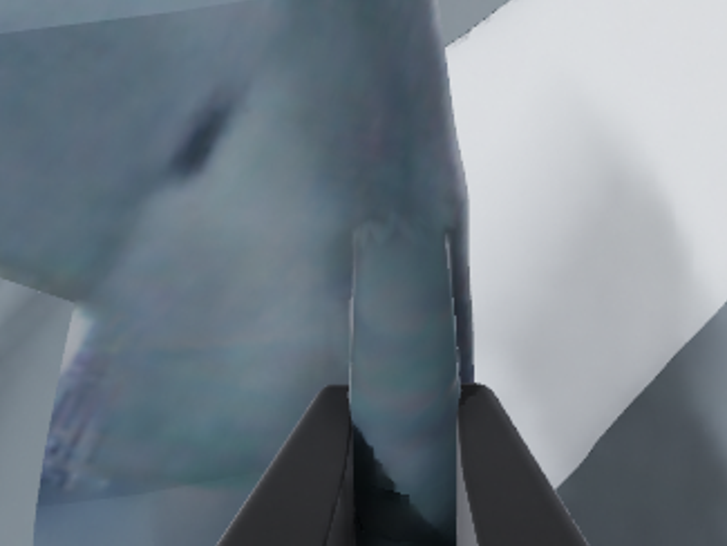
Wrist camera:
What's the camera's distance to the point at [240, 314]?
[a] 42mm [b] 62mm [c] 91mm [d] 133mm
c
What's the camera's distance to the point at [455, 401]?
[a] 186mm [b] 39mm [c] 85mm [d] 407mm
c
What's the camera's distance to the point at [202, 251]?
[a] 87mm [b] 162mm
a
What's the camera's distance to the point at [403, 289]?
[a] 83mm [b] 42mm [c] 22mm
a
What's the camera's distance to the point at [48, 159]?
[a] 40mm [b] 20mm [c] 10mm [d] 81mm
d
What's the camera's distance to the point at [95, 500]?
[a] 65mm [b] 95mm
b
